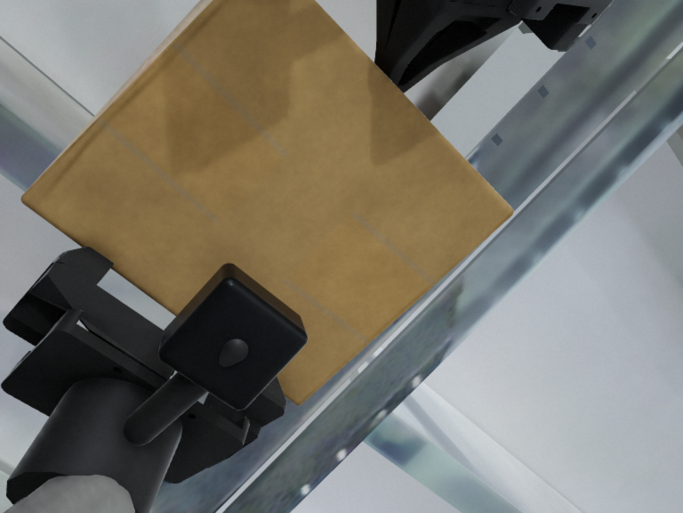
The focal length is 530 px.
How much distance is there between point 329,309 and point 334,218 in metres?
0.053

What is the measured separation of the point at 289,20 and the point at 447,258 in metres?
0.146

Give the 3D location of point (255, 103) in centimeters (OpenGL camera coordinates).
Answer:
(-3.9, 6.9, -24.0)

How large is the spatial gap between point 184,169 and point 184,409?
10.8cm

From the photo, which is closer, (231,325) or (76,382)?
(231,325)

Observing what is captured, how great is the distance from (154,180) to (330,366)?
14.2 cm

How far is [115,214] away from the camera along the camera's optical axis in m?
0.249

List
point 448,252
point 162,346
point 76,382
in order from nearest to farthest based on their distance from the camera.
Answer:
point 162,346, point 76,382, point 448,252

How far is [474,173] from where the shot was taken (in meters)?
0.273

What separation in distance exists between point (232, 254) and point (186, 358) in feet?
0.274

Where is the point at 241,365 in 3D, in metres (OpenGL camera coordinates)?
(-0.038, -0.041, -0.199)

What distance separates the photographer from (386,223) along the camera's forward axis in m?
0.275

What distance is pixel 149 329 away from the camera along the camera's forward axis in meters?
0.247

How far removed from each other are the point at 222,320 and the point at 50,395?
11.6 centimetres

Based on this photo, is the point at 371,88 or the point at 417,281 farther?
the point at 417,281

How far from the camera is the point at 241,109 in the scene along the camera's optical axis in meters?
0.240

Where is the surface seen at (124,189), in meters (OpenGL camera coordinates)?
(-0.101, 0.031, -0.245)

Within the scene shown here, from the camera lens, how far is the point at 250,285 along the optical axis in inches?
7.84

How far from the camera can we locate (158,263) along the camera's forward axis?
0.263 meters

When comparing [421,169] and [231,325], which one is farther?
[421,169]

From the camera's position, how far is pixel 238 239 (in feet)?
0.869

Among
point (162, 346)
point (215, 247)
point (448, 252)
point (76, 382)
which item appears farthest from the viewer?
point (448, 252)

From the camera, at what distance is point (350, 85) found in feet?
0.800
